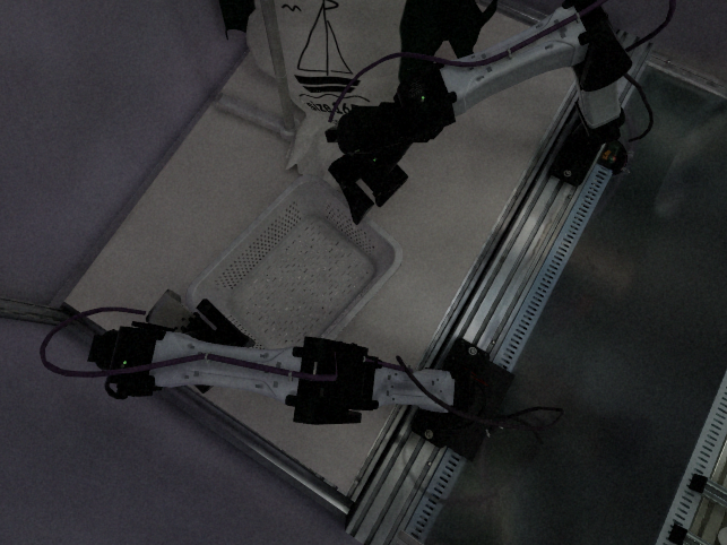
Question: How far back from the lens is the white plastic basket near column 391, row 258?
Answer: ~81.4 cm

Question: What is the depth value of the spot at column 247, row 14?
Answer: ~88.9 cm

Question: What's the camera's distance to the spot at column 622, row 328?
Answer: ~87.7 cm

